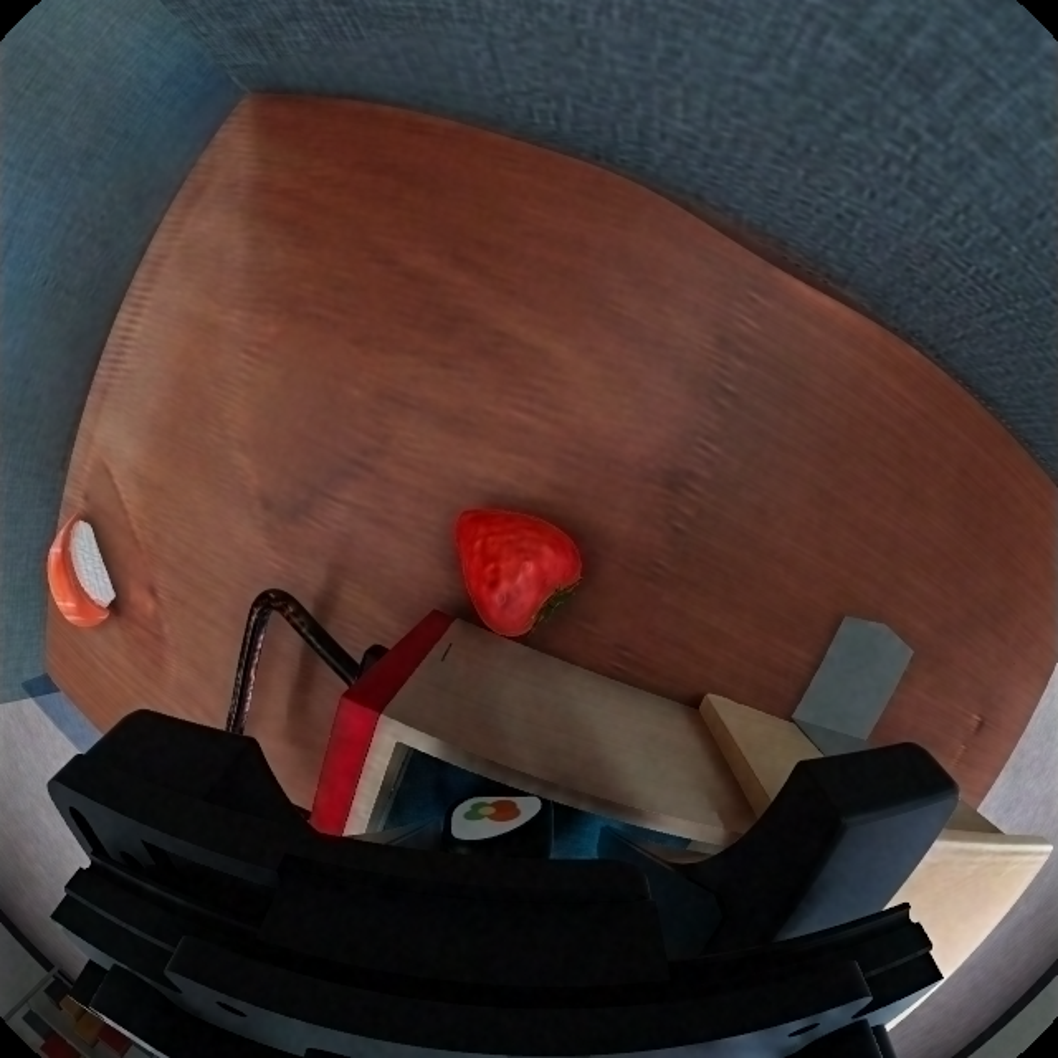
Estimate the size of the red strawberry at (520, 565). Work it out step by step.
Actual size ≈ 4.0 cm
Edges: (508, 511), (535, 626)
Size in pixels = √((535 - 508)² + (626 - 511)²) = 118 px
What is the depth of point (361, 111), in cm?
17.7
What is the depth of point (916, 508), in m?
0.18
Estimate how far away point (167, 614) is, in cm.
20.7
